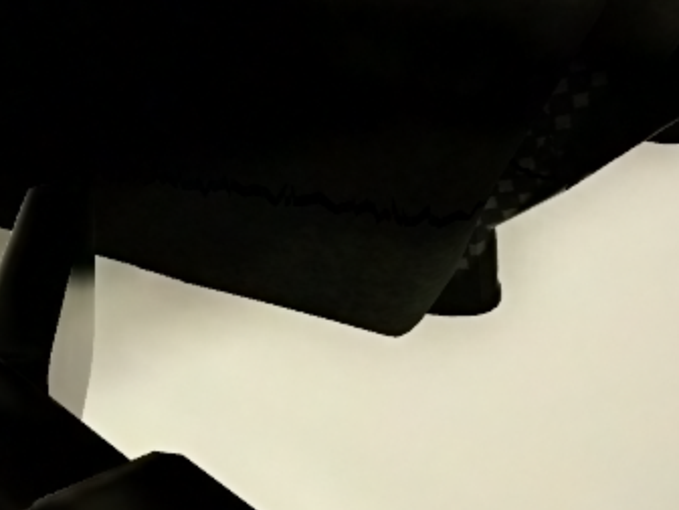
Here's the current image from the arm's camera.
1. Is point [128, 399] further back in the scene than point [457, 134]?
a. No
b. Yes
b.
2. Which sits in front relative to the camera, point [219, 466] or point [83, 19]?
a. point [219, 466]
b. point [83, 19]
b.
3. Need to know the nearer one: point [502, 488] or point [33, 7].
a. point [33, 7]
b. point [502, 488]
a.
